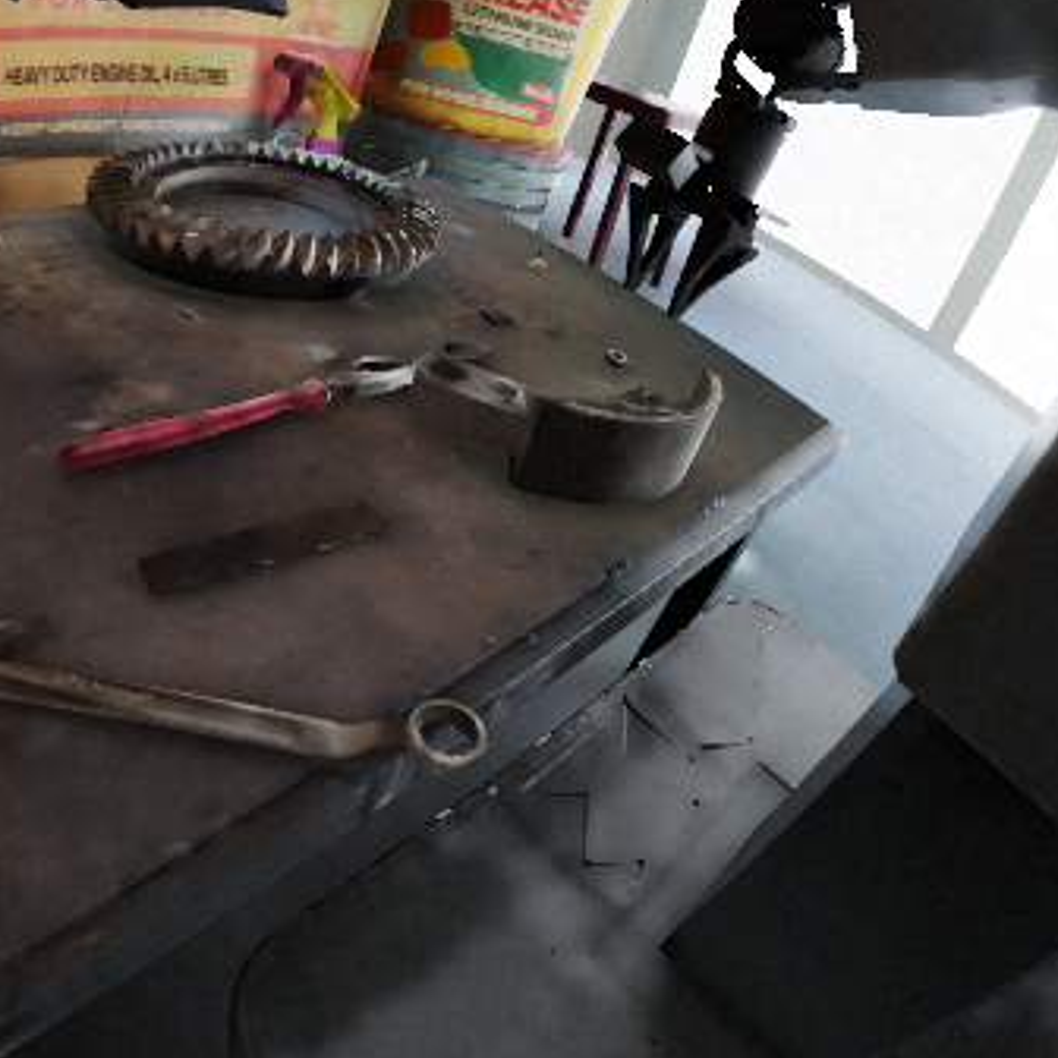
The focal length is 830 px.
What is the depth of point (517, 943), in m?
0.36
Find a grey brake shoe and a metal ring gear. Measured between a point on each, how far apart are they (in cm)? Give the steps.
Grey brake shoe: pixel (606, 442), depth ≈ 41.0 cm
Metal ring gear: pixel (329, 266), depth ≈ 50.0 cm
Gap in the image plane ≈ 20.9 cm
Depth gap = 50.0 − 41.0 = 9.0 cm
Distance = √(gap in the image plane² + depth gap²) = √(20.9² + 9.0²) = 22.8 cm
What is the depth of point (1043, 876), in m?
0.23
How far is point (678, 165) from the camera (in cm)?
42.5
